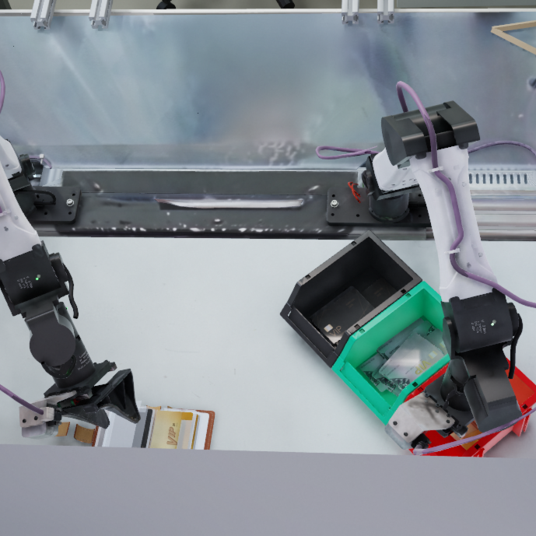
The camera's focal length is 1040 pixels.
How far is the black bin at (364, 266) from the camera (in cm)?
154.8
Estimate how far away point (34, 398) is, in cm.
155.8
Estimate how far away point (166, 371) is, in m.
1.565
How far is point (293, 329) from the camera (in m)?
1.553
